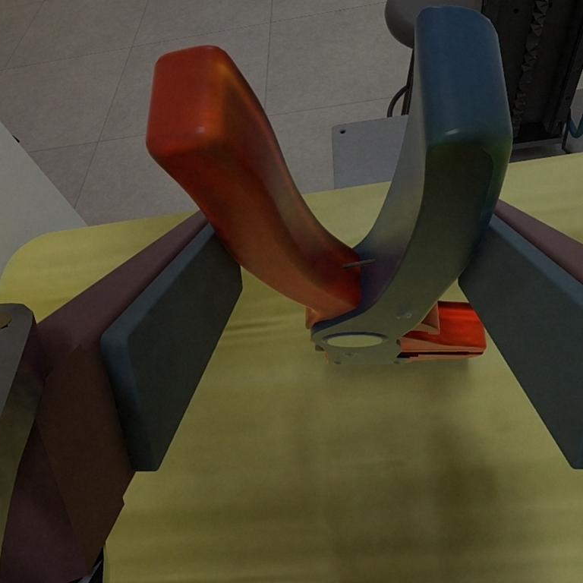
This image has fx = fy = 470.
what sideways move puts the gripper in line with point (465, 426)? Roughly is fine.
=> Right 0.06 meters.
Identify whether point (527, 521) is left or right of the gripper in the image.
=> Right.
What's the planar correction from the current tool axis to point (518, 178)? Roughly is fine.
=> Right 0.11 meters / down 0.02 meters.
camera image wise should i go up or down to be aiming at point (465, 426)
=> Down.
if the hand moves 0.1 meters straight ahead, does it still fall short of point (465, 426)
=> No.
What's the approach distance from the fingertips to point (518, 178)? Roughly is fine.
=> 0.20 meters.
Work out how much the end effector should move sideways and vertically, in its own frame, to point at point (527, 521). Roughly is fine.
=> Right 0.08 meters / down 0.13 meters.
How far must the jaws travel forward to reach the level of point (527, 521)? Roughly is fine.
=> 0.04 meters.
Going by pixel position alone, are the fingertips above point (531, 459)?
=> Yes.
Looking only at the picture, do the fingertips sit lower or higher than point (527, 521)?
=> Higher.
